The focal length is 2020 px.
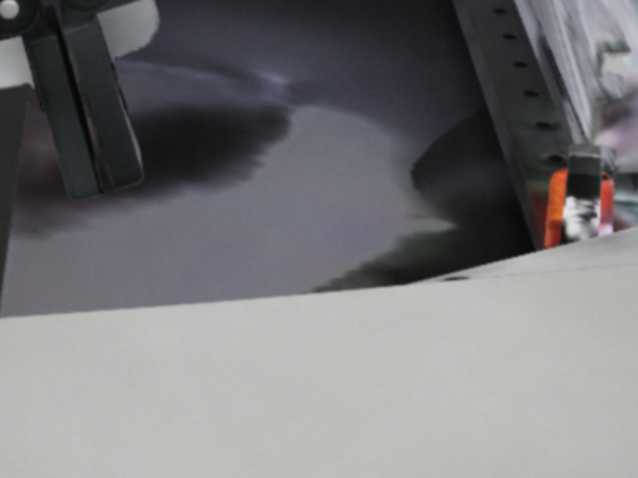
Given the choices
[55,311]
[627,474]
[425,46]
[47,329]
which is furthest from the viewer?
[425,46]

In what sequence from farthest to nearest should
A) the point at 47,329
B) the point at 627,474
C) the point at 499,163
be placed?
1. the point at 499,163
2. the point at 47,329
3. the point at 627,474

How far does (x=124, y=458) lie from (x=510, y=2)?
0.512 metres

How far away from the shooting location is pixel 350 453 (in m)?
0.308

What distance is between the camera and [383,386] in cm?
32.5

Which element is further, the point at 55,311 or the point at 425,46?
the point at 425,46

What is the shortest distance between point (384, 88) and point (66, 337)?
1.397 feet

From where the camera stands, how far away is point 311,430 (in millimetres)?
314

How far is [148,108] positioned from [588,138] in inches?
6.77

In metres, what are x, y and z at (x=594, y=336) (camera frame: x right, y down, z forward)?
(0.046, 0.016, 0.338)

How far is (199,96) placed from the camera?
2.433 feet

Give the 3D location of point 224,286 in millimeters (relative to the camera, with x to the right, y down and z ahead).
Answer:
(-29, 14, 621)

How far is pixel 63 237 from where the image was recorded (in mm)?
646

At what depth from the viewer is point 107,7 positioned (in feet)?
1.335

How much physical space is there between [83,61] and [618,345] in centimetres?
13.2

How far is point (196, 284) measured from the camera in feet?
2.040

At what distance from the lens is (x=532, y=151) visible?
2.219ft

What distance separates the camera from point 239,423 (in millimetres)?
315

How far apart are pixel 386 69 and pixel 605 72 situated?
15.3cm

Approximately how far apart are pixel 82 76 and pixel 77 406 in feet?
0.357

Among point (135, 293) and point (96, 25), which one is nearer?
point (96, 25)

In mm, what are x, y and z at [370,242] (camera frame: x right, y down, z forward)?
(17, 1, 648)

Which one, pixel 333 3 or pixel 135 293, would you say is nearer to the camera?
pixel 135 293
